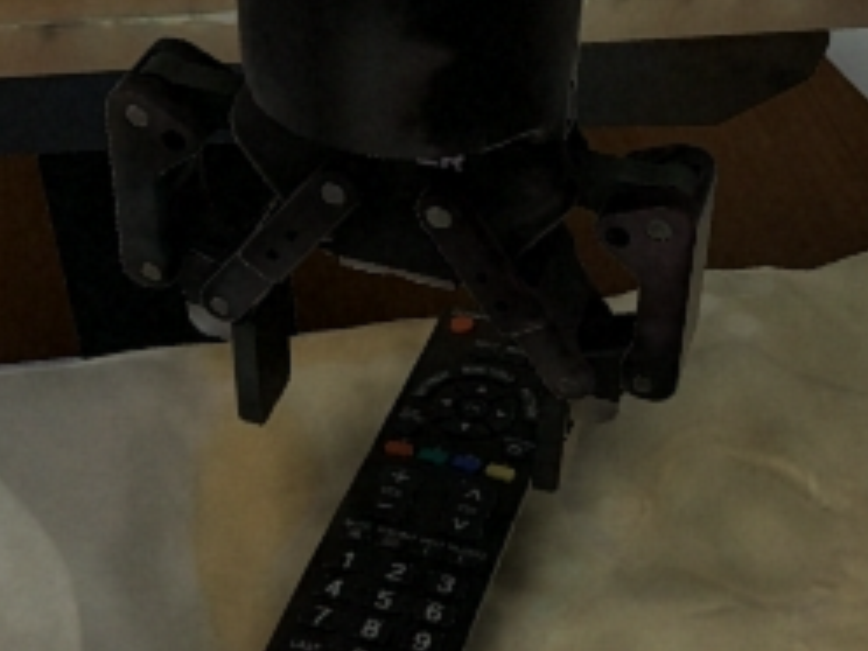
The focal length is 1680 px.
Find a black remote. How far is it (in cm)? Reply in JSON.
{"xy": [460, 418], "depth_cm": 51.5}
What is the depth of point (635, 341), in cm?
39.4
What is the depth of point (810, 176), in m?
1.834
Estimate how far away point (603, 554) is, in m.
0.502
